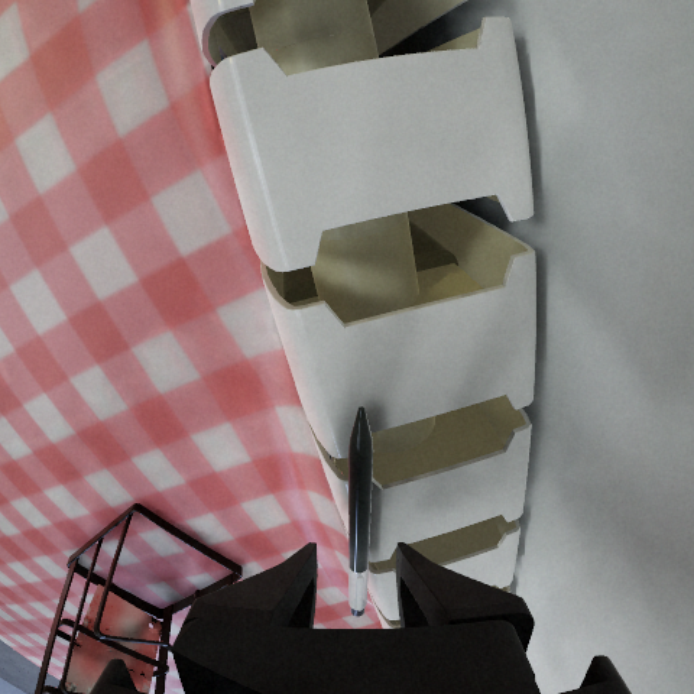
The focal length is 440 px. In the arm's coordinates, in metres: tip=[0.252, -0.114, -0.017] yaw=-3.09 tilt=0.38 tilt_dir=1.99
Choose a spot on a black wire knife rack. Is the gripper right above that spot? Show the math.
Black wire knife rack: pixel (236, 568)
Where the gripper would land: (353, 540)
Error right in the image: about -0.087 m
Error up in the image: about -0.196 m
Image right, in the arm's axes = (cos(yaw), sin(yaw)) = (cos(-3.09), sin(-3.09)) = (-0.999, -0.052)
Image up, in the arm's axes = (-sin(yaw), cos(yaw)) = (0.052, -0.999)
Move = error right * image right + error up * image up = -0.087 * (-0.999, -0.052) + (-0.196) * (0.052, -0.999) = (0.077, 0.200) m
Goal = tip + move = (0.252, -0.114) + (0.077, 0.200) = (0.329, 0.086) m
Distance to move = sqrt(0.077^2 + 0.200^2) = 0.214 m
Lined up (within 0.02 m)? 0.214 >= 0.02, so no
